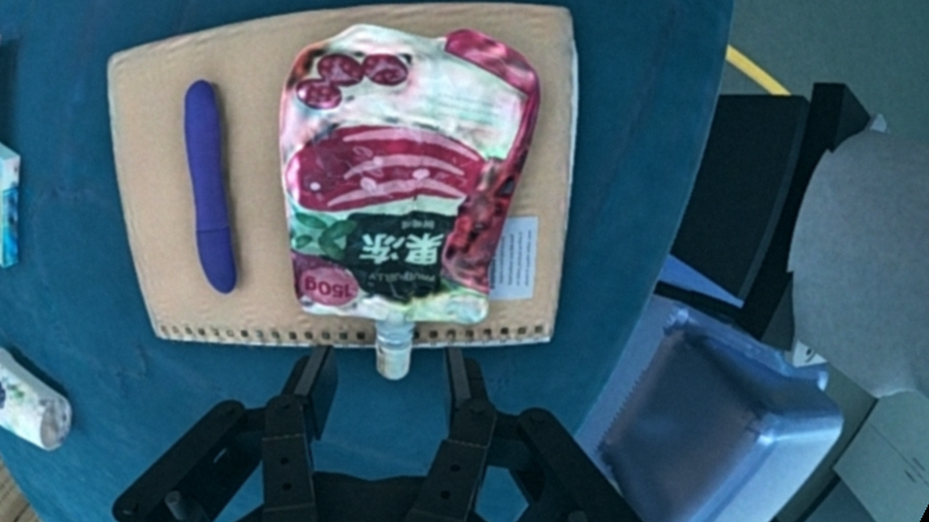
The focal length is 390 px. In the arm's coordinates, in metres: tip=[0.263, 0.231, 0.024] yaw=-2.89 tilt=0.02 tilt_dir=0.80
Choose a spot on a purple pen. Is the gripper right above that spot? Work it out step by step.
Purple pen: at (213, 211)
Going straight down, the gripper lands at: (389, 358)
Offset right in the picture ≈ -0.072 m
Offset up in the picture ≈ 0.066 m
Picture right, in the arm's axes = (cos(yaw), sin(yaw)) = (cos(-2.89), sin(-2.89)) = (-0.969, -0.249)
Picture up, in the arm's axes = (-sin(yaw), cos(yaw)) = (0.249, -0.969)
Move = offset right × picture right + offset up × picture up = -0.072 × (-0.969, -0.249) + 0.066 × (0.249, -0.969) = (0.086, -0.046) m
New position = tip + move = (0.263, 0.231) + (0.086, -0.046) = (0.349, 0.185) m
Length of the move = √(0.086² + (-0.046)²) = 0.098 m
Lined up (within 0.02 m)? 0.098 ≥ 0.02, so no
